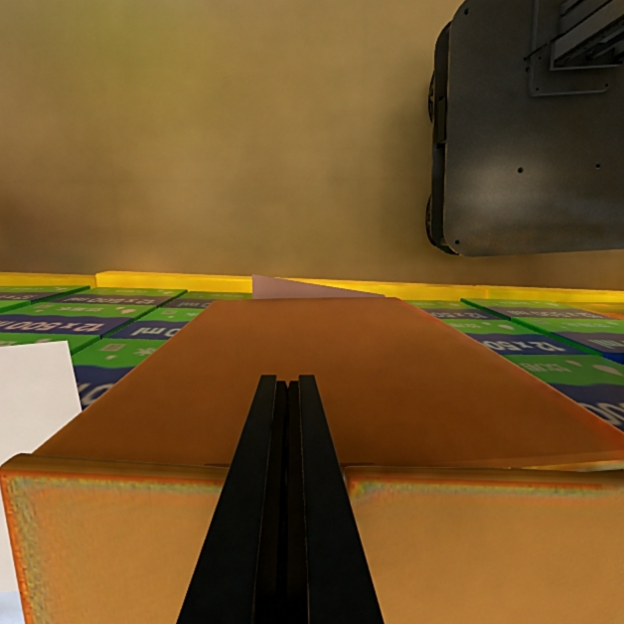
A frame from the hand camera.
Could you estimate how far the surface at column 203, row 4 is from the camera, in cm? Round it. 105
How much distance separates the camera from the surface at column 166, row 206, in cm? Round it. 117
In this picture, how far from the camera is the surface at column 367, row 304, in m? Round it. 0.30
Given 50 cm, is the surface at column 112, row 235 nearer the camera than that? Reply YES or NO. NO.
